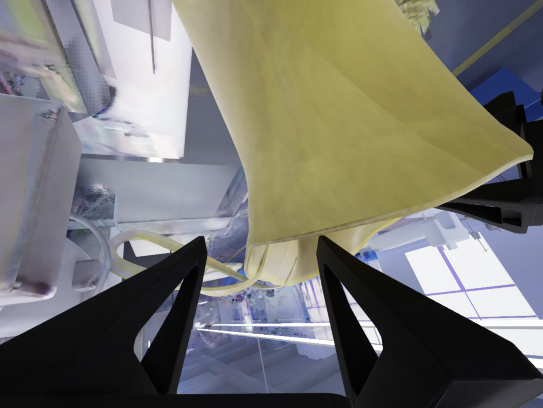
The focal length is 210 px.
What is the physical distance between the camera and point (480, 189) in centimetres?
17.5

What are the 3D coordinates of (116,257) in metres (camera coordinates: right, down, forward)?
(-0.171, 0.058, 0.226)

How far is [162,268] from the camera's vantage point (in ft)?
0.244

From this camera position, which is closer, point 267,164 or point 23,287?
point 267,164

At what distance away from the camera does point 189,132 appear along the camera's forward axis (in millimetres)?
361

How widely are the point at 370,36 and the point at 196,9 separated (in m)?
0.123

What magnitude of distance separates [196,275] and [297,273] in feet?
0.930

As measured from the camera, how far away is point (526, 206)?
0.152 metres

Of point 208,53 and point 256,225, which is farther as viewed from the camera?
point 208,53

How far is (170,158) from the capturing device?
408 mm

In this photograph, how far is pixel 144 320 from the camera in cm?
6.1

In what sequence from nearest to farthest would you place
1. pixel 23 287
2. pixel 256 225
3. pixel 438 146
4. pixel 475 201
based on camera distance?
pixel 438 146
pixel 256 225
pixel 23 287
pixel 475 201

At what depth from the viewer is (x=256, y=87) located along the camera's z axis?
0.267 ft

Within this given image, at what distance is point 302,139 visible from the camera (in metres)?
0.068

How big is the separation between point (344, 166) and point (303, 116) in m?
0.023

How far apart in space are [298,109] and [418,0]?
2.274 feet

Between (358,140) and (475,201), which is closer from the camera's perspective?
(358,140)

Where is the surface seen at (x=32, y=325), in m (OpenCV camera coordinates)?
(-0.249, 0.125, 0.215)

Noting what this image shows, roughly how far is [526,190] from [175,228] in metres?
0.802

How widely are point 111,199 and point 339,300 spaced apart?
0.565 metres

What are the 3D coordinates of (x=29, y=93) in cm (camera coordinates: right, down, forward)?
(-29.9, -13.7, 24.5)

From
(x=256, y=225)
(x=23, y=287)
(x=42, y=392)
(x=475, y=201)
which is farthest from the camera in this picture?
(x=475, y=201)

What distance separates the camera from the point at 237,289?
5.77 inches
